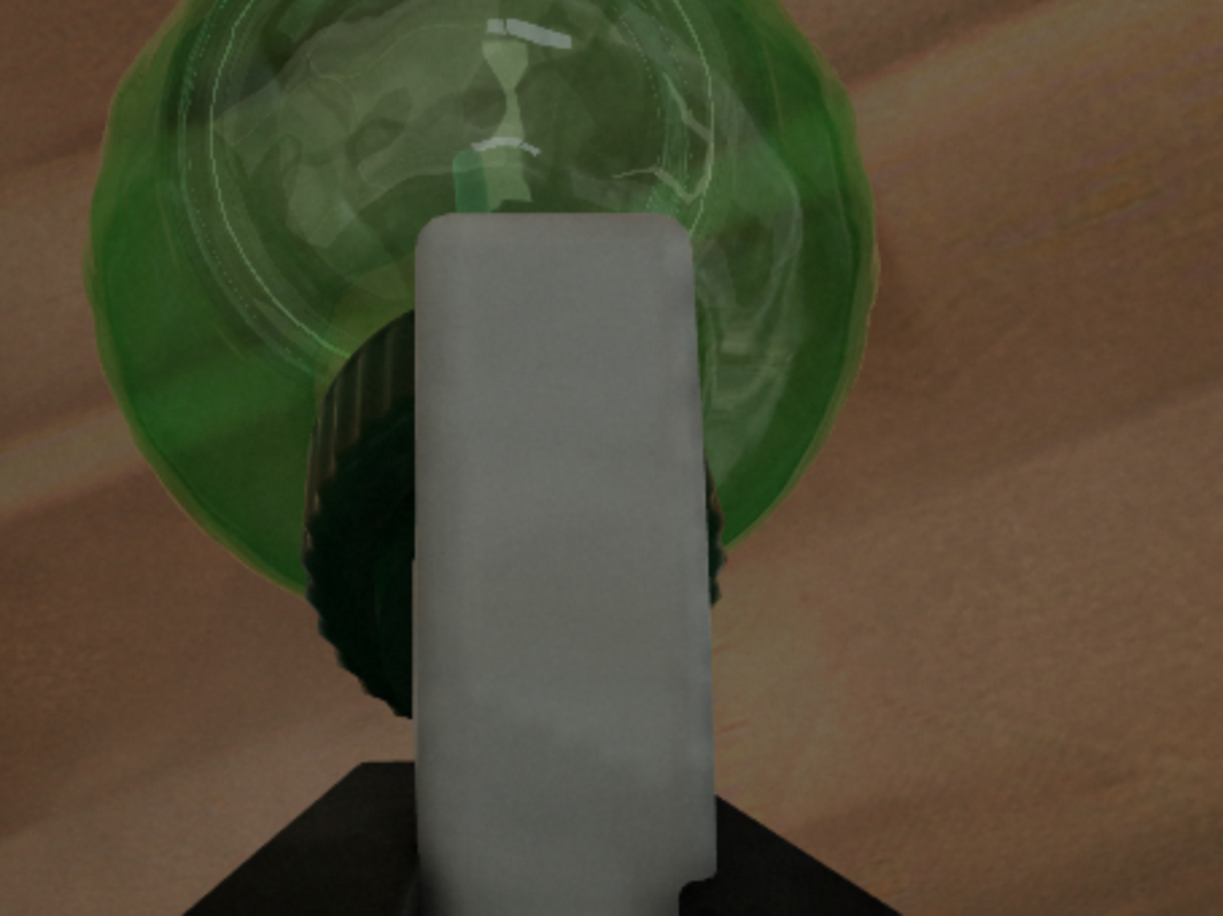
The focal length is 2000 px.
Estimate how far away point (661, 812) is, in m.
0.09
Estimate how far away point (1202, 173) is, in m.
0.27
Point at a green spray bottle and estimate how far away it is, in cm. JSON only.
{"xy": [383, 184], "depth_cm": 17.4}
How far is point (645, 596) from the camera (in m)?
0.09
